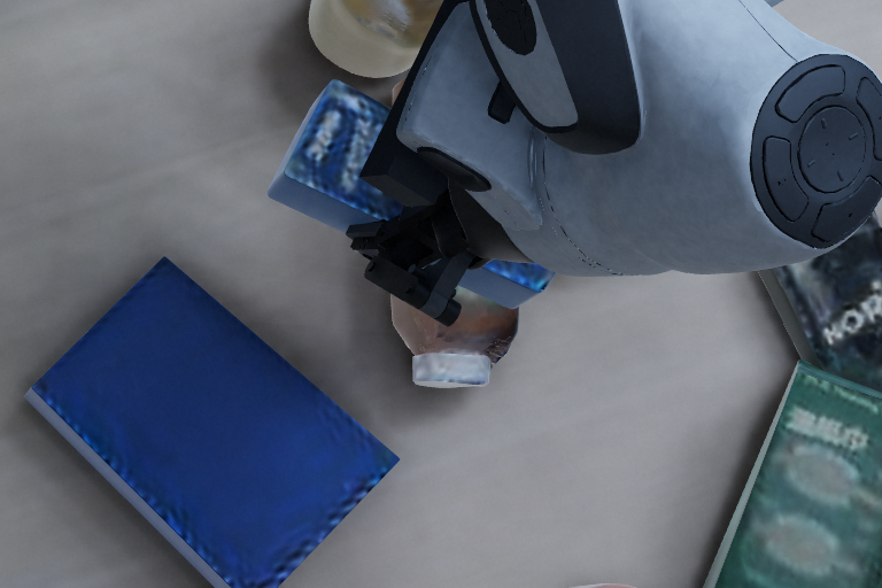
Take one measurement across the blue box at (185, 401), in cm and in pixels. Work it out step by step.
Physical size ≈ 15.4 cm
Opposite edges: (102, 318), (323, 539)
Size in the image = √((323 - 102)² + (539 - 318)²) = 313 px
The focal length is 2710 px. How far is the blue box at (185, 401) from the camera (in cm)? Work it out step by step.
Distance from the camera = focal length · physical size / size in the image = 2710 · 15.4 / 313 = 133.3 cm
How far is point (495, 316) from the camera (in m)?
1.37
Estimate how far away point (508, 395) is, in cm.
141.6
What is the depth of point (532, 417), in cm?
141.6
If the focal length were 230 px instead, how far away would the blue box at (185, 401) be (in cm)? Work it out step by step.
Distance from the camera = focal length · physical size / size in the image = 230 · 15.4 / 313 = 11.3 cm
